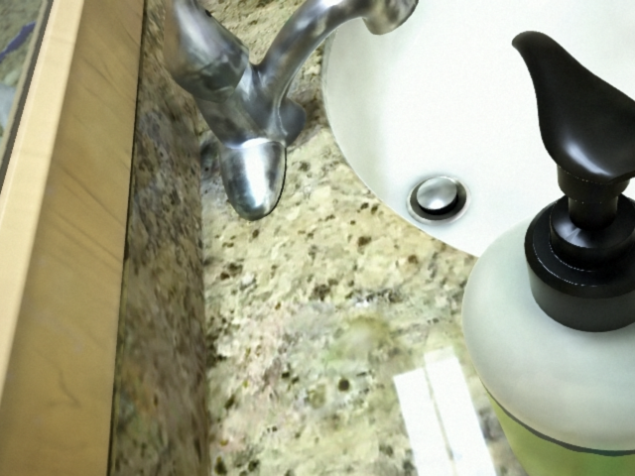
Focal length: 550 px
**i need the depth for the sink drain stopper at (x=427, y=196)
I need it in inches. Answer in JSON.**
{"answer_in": 19.9}

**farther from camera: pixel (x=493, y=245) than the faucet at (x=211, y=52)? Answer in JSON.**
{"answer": false}

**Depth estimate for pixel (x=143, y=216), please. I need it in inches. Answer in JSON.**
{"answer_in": 12.2}

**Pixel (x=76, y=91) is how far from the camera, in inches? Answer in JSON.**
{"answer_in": 11.3}

